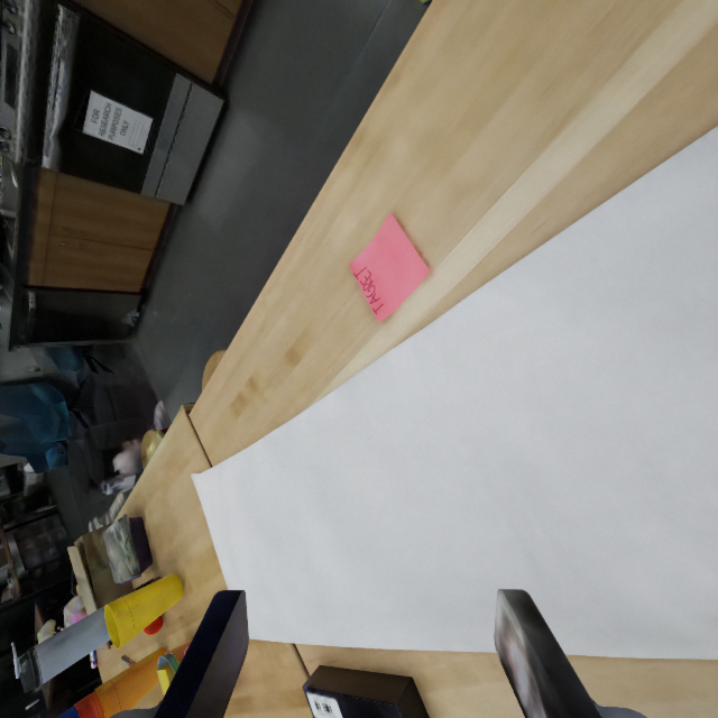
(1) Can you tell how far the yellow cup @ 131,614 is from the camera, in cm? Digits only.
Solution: 65.0
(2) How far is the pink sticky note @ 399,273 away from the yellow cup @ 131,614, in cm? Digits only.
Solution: 83.8
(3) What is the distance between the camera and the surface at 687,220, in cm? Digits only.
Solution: 20.3
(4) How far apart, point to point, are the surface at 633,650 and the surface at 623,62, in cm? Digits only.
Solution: 41.8
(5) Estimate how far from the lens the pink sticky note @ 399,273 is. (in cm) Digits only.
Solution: 33.2
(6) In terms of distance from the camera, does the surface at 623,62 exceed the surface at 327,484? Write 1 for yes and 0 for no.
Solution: 0
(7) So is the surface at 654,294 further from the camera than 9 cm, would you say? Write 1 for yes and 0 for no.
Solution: 1
